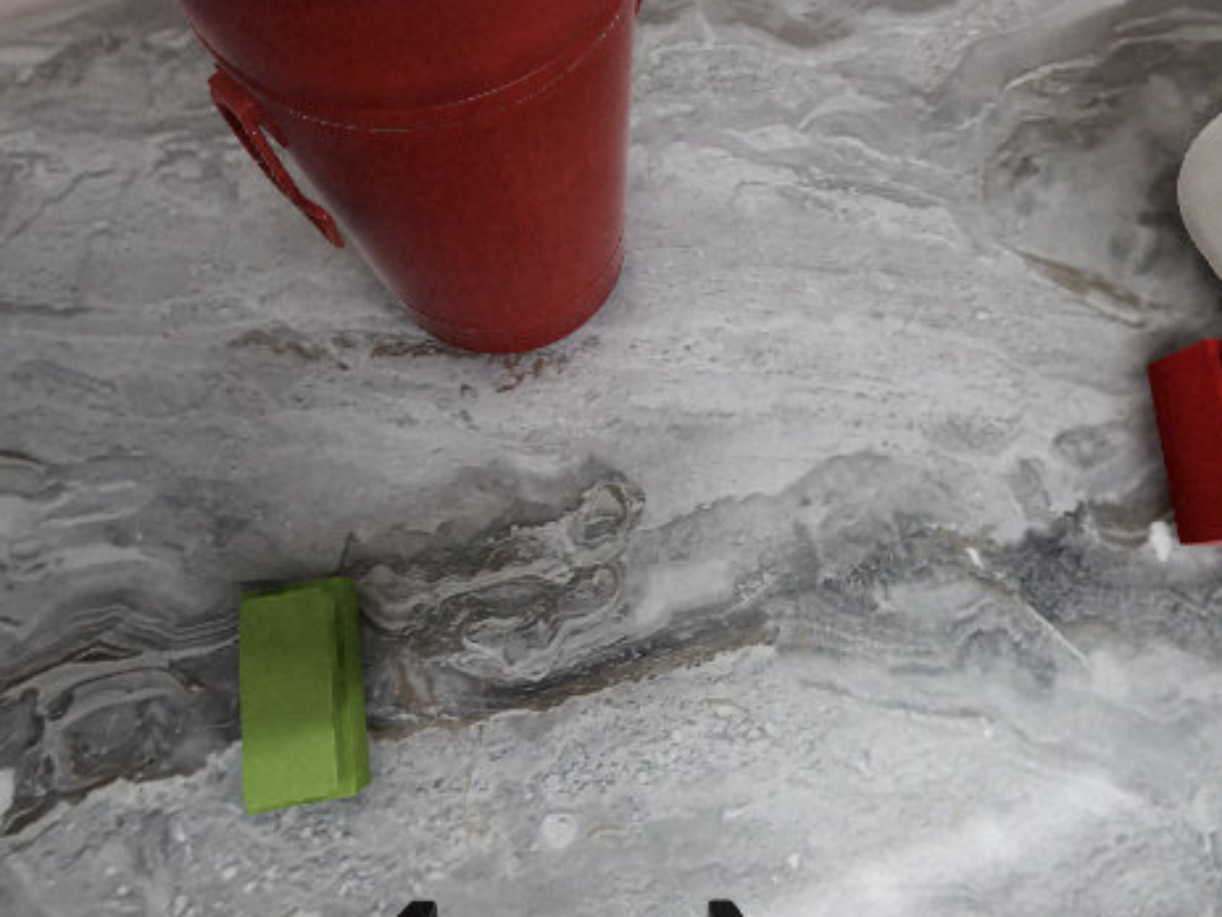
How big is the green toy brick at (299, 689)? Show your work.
Actual size ~ 6.2 cm
Edges: (292, 585), (307, 803)
Apparent size = sqrt((307 - 292)**2 + (803 - 585)**2) = 219 px
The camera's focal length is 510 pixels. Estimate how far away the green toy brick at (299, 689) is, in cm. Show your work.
Depth = focal length * actual size / apparent size = 510 * 6.2 / 219 = 14.4 cm
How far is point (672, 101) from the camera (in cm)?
20.5
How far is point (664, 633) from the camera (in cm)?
16.3
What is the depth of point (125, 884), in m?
0.152
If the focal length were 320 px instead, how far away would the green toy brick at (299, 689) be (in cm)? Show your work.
Depth = focal length * actual size / apparent size = 320 * 6.2 / 219 = 9.1 cm
